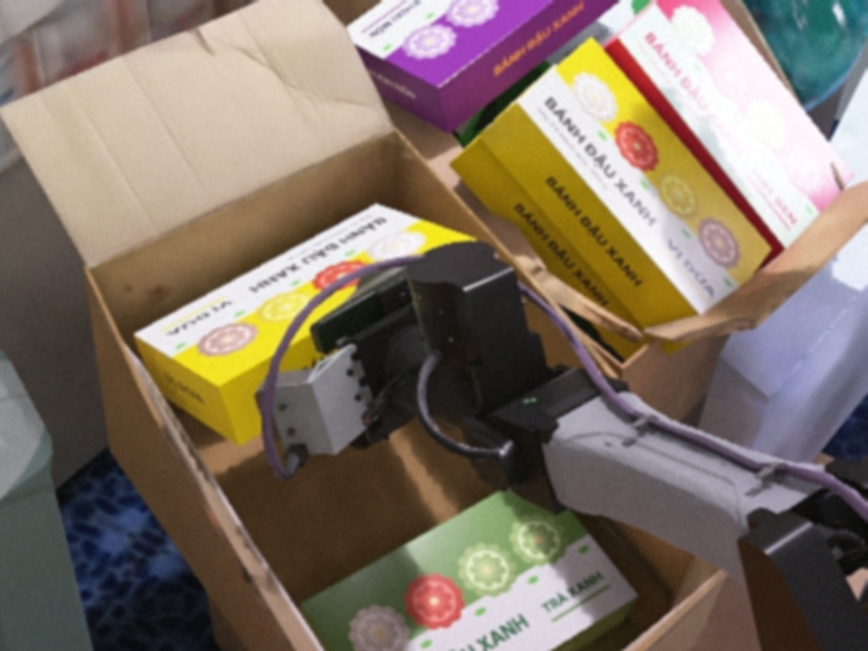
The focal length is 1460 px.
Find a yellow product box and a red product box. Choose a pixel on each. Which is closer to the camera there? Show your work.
Yellow product box: pixel (557, 140), depth ≈ 113.3 cm
Red product box: pixel (764, 142), depth ≈ 126.0 cm
Compare the depths: 113.3 < 126.0
Closer: yellow product box
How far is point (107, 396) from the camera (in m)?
1.186
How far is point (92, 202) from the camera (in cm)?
110.6
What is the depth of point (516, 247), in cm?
119.0
